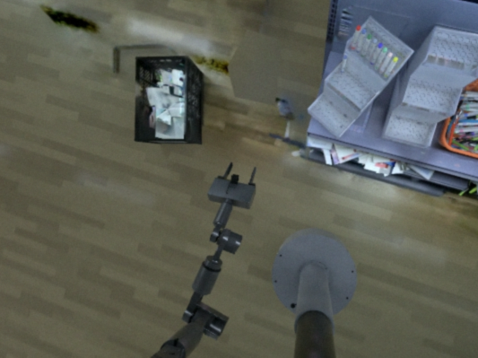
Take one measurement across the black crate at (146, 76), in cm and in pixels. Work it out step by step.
Physical size ≈ 55.3 cm
Opposite edges: (168, 143), (169, 55)
Size in the image = sqrt((169 - 168)^2 + (143 - 55)^2) = 88 px
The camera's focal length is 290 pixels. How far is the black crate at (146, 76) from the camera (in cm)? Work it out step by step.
Distance from the camera = focal length * physical size / size in the image = 290 * 55.3 / 88 = 182.2 cm
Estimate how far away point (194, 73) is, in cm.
195.4
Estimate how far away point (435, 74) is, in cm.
80.3
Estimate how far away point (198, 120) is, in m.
2.055
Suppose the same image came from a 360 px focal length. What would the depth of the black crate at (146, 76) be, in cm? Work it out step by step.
Distance from the camera = focal length * physical size / size in the image = 360 * 55.3 / 88 = 226.2 cm
